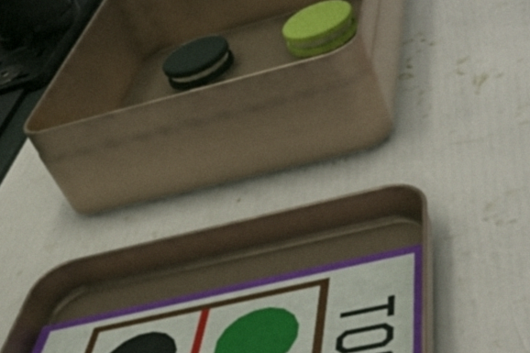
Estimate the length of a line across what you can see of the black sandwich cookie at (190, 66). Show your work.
True span ≈ 4.2 cm
Edges: (167, 78), (229, 47)
Span in pixels = √((229 - 167)² + (78 - 47)²) = 69 px
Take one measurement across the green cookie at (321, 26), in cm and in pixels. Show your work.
True span ≈ 4.5 cm
Edges: (286, 39), (354, 16)
Span in pixels = √((354 - 286)² + (39 - 16)²) = 72 px
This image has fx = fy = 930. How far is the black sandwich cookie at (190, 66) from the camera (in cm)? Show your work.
Distance from the camera = focal length × true span / span in pixels = 930 × 4.2 / 69 = 56.6 cm
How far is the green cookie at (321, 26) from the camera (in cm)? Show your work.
Distance from the camera = focal length × true span / span in pixels = 930 × 4.5 / 72 = 58.1 cm
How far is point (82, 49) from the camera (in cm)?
55.4
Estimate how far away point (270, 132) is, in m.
0.453
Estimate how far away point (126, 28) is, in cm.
61.2
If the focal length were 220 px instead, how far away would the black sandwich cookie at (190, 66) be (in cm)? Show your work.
Distance from the camera = focal length × true span / span in pixels = 220 × 4.2 / 69 = 13.4 cm
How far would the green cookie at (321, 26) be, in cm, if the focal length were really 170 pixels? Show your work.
Distance from the camera = focal length × true span / span in pixels = 170 × 4.5 / 72 = 10.6 cm
